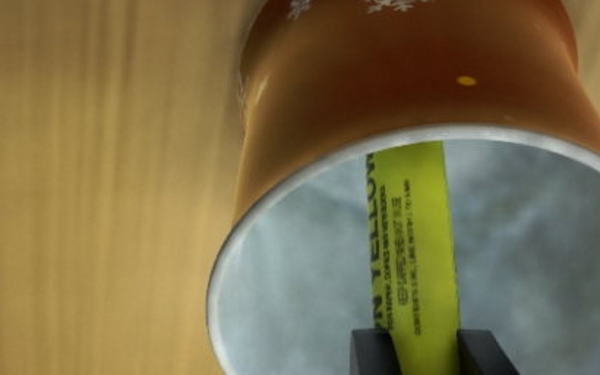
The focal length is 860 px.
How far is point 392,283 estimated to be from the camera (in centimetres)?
17.0

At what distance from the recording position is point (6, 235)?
27.9cm

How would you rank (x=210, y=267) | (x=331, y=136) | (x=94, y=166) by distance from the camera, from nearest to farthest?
(x=331, y=136)
(x=94, y=166)
(x=210, y=267)

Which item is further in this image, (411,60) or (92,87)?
(92,87)

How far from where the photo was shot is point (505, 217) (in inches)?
9.37

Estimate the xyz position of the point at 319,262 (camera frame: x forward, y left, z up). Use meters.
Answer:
(0.231, -0.005, -0.020)

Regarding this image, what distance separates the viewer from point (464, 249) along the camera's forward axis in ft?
0.785

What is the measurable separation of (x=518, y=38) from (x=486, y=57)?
17 millimetres

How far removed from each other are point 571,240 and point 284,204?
7.5 cm

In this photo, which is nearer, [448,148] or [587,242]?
[587,242]

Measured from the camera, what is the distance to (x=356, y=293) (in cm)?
22.9

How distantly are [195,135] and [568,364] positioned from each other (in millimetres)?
123

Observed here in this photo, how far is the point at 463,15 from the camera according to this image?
0.595 feet

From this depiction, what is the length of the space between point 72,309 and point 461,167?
0.145 m

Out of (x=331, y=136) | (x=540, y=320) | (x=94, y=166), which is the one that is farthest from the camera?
(x=94, y=166)

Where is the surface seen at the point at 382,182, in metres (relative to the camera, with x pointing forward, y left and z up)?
(0.182, -0.018, 0.001)

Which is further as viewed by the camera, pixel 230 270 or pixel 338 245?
pixel 338 245

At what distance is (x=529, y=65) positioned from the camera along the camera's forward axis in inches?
6.68

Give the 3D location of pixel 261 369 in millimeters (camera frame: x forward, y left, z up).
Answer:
(187, 9, -40)

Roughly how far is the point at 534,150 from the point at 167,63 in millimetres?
105

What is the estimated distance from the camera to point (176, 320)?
0.302 m

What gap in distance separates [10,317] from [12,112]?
0.088 m

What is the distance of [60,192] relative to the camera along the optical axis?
0.268 m
